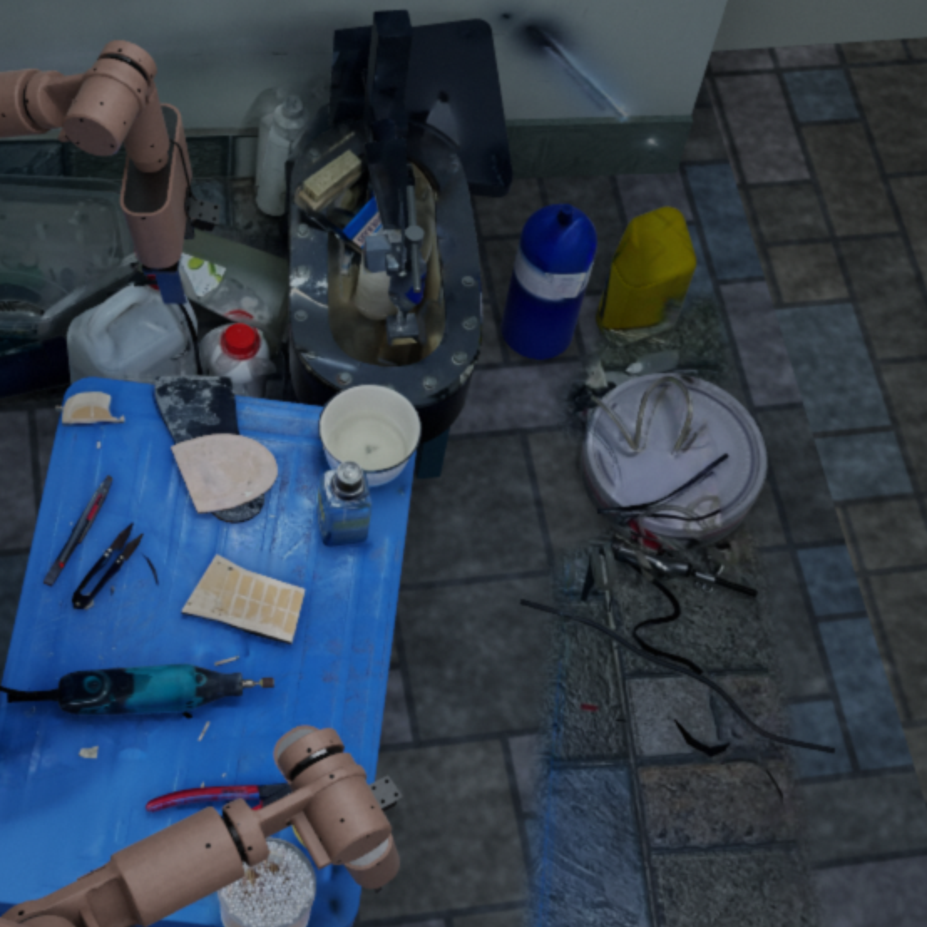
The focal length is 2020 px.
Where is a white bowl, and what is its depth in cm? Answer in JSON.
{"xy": [362, 425], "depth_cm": 239.2}
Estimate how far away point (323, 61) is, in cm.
298.0
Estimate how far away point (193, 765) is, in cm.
216.2
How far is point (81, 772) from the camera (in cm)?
214.7
